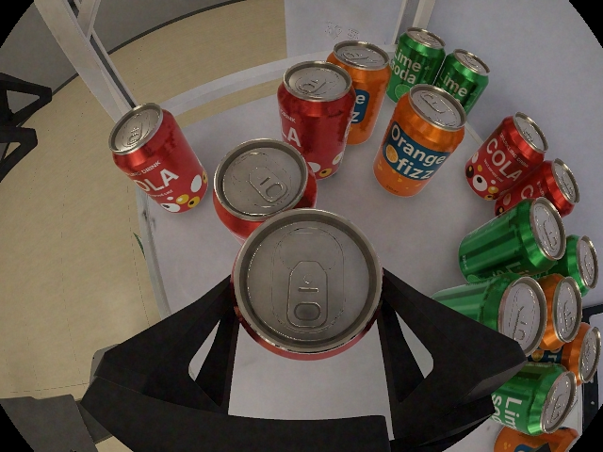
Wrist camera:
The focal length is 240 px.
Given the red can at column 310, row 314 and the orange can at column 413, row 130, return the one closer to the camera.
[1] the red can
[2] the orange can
[1] the red can
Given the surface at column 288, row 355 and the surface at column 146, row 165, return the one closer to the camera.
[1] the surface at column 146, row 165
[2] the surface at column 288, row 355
[2] the surface at column 288, row 355
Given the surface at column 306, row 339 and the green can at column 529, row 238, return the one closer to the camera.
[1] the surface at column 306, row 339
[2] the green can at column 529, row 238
[1] the surface at column 306, row 339
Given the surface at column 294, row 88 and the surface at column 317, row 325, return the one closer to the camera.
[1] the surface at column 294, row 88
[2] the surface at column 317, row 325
[2] the surface at column 317, row 325
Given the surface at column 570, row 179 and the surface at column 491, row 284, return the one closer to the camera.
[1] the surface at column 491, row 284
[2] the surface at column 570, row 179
[1] the surface at column 491, row 284
